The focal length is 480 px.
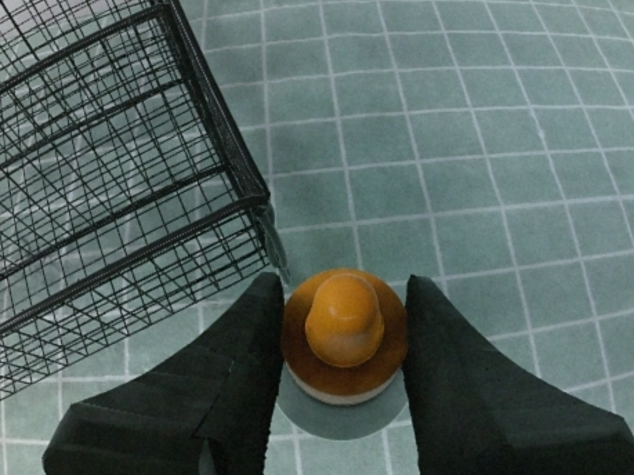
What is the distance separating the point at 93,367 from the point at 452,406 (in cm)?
25.0

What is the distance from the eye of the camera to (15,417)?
243 millimetres

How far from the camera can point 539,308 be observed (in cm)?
25.9

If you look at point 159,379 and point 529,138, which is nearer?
point 159,379

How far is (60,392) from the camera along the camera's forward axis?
0.248 metres

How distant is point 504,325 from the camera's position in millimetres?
256

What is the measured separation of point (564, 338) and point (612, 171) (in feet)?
0.433

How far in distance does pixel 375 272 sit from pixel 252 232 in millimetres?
76

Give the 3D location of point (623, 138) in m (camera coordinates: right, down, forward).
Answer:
(0.231, -0.076, 0.303)

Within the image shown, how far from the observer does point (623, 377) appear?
24.0 cm

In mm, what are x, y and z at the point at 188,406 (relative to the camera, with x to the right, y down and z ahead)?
(-18, 23, 61)

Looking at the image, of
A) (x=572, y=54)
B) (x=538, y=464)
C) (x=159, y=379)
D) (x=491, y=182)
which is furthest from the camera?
(x=572, y=54)

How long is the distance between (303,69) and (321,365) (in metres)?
0.272

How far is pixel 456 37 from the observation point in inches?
13.35

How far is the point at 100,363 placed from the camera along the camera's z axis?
0.838 feet

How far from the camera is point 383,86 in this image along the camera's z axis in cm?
32.1

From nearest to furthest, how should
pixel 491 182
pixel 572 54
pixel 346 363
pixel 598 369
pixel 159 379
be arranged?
pixel 159 379 < pixel 346 363 < pixel 598 369 < pixel 491 182 < pixel 572 54

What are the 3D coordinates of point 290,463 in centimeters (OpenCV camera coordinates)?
(-1.5, 12.0, 23.3)

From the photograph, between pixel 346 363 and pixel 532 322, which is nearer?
pixel 346 363

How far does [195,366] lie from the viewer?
74 mm

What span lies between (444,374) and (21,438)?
28.2cm

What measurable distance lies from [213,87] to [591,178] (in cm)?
26.4

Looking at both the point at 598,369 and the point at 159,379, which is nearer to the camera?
the point at 159,379
